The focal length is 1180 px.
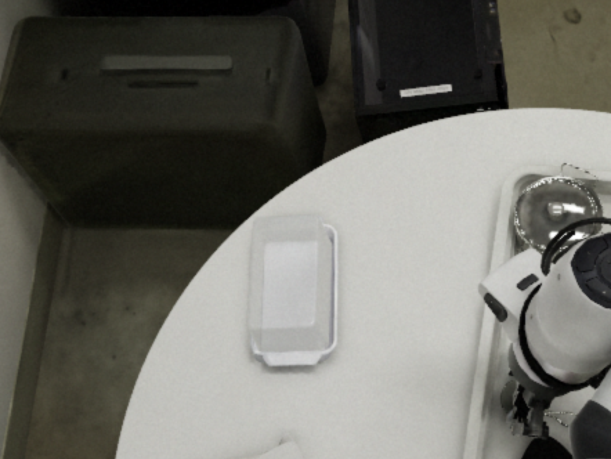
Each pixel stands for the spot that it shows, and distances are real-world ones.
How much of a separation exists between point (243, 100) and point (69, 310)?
0.584m

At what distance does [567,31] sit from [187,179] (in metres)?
0.792

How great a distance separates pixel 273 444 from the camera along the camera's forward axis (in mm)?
1271

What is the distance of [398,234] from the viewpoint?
1.353 metres

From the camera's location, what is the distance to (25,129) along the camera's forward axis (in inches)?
75.62

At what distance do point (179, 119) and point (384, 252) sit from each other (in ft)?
2.070

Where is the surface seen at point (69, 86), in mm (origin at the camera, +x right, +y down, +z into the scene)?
(-383, -232, 1928)

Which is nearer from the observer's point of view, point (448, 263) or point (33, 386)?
point (448, 263)

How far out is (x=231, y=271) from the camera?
1.368 meters

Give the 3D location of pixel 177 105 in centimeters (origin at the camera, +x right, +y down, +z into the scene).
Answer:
(-20.3, -19.6, 187.9)

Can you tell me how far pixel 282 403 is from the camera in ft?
4.230

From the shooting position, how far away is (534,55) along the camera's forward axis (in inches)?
88.09

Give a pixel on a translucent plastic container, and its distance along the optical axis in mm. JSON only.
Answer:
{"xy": [266, 357], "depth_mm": 1296}

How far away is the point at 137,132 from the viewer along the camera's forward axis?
1886mm

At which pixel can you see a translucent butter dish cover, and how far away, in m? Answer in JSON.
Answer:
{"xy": [304, 271], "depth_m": 1.267}

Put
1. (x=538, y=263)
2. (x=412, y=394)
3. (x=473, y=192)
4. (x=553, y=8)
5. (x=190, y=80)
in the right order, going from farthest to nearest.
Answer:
1. (x=553, y=8)
2. (x=190, y=80)
3. (x=473, y=192)
4. (x=412, y=394)
5. (x=538, y=263)

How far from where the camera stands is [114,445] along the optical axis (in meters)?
2.053

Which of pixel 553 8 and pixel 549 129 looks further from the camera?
pixel 553 8

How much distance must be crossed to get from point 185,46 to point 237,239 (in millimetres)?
632
